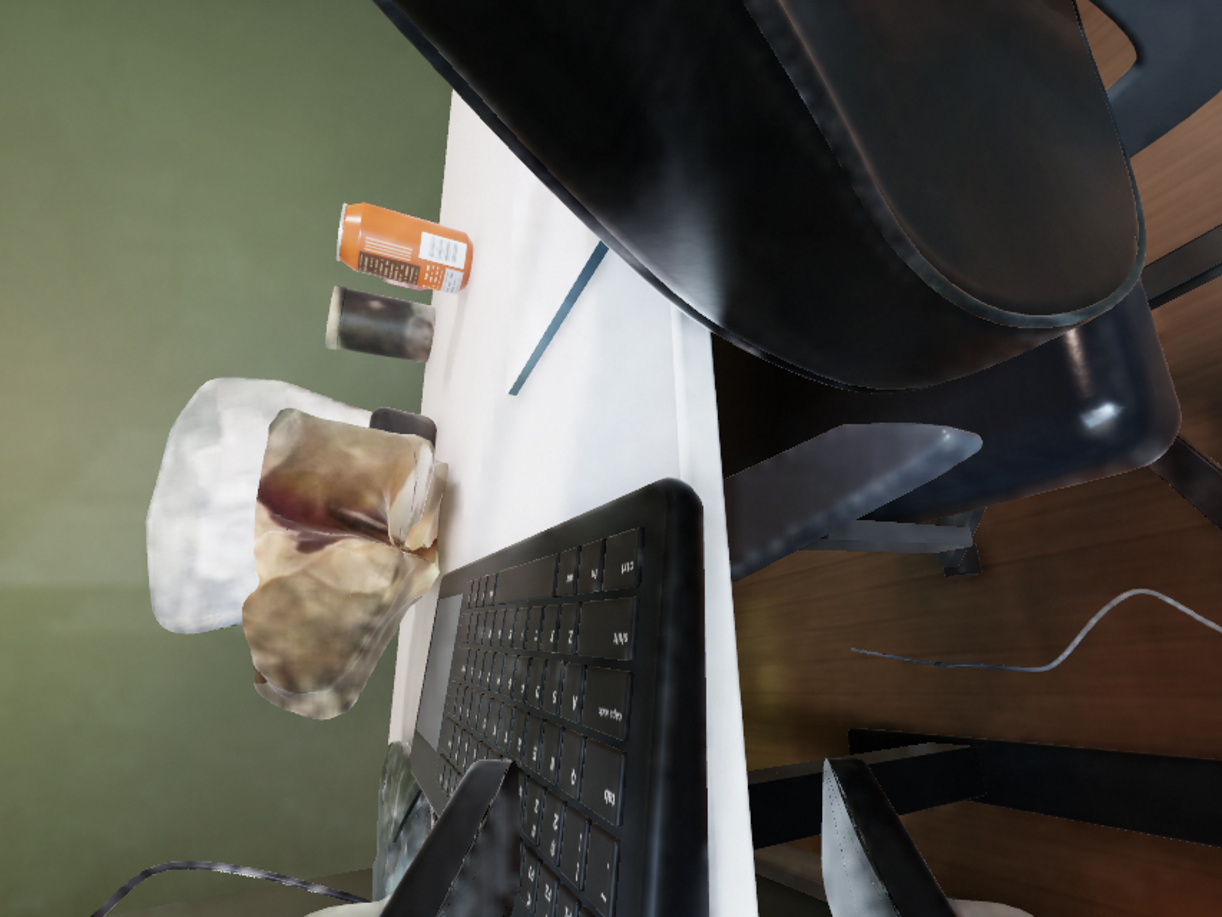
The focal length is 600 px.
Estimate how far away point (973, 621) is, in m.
0.87
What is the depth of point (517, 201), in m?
0.42
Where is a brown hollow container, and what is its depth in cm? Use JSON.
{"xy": [363, 582], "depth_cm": 41.4}
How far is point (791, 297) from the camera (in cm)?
17.8
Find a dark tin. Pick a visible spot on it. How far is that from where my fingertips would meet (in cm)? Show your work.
Where the fingertips would meet: at (670, 813), depth ≈ 9.9 cm
Dark tin: at (347, 317), depth ≈ 82.3 cm
Ahead = object depth − fingertip depth = 82.3 − 9.9 = 72.4 cm
Right of the fingertips ≈ -45.0 cm
Down from the fingertips ≈ -25.3 cm
Distance = √(ahead² + right² + down²) = √(72.4² + (-45.0)² + (-25.3)²) = 88.9 cm
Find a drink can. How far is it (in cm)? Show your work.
Location: (360, 228)
Edges: (396, 280), (412, 216)
Size in the image = √((412 − 396)² + (280 − 216)²) = 66 px
Actual size ≈ 6.4 cm
Depth = focal length × actual size ÷ size in the image = 600 × 6.4 ÷ 66 = 58.2 cm
